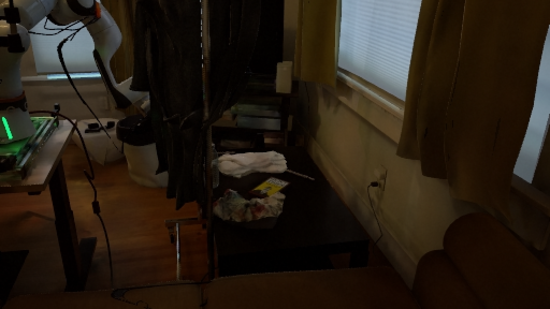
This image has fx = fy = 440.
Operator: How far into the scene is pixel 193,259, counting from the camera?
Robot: 217 centimetres from the camera.
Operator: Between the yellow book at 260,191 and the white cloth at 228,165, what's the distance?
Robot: 24 centimetres or so.
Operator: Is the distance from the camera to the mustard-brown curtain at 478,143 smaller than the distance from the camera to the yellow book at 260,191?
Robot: yes
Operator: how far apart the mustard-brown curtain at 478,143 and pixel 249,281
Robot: I'd say 79 centimetres.
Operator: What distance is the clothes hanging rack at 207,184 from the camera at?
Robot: Close to 143 centimetres.
